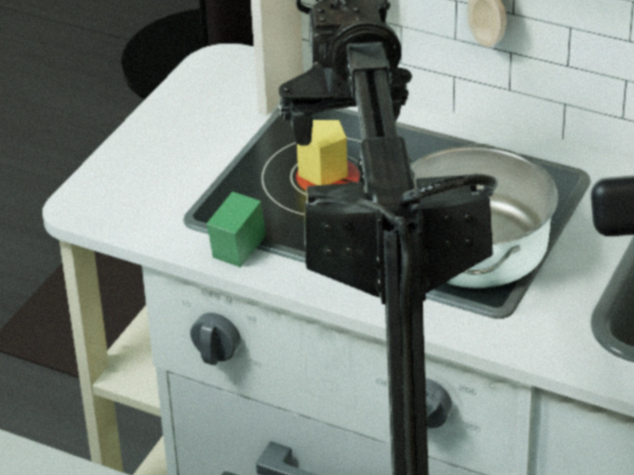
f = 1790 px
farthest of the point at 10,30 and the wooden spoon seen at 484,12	The point at 10,30
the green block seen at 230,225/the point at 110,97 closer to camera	The green block seen at 230,225
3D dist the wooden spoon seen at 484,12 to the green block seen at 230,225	0.27 m
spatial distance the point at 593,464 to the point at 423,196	0.40 m
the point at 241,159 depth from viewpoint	1.46 m
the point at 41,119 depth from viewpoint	2.48 m
